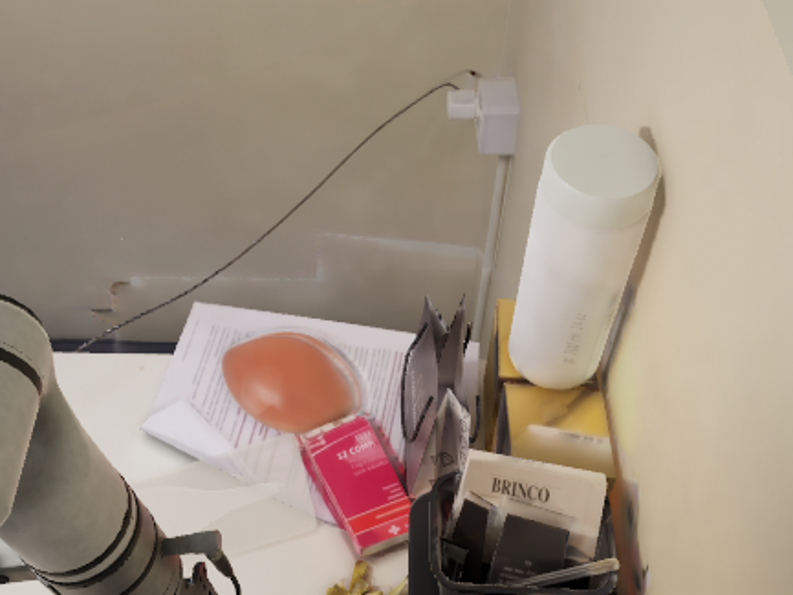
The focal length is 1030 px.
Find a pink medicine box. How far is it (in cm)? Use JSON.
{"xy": [358, 456], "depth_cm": 91.4}
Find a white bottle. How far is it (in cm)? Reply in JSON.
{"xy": [548, 339], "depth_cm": 76.8}
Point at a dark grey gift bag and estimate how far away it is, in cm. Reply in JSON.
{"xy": [444, 354], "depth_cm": 93.6}
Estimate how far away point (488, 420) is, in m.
0.913
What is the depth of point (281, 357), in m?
0.960
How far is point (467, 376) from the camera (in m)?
0.979
